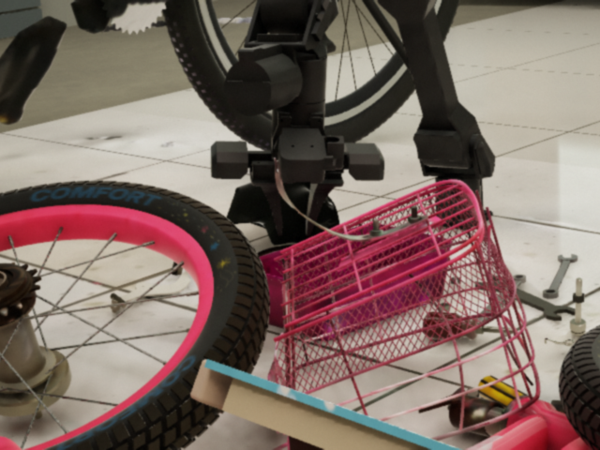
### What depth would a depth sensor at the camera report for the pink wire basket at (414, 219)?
~1.16 m.

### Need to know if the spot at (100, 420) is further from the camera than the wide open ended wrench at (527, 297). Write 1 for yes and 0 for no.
0

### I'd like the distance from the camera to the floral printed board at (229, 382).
~0.67 m.

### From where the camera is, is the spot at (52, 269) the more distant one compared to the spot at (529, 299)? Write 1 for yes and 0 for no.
1

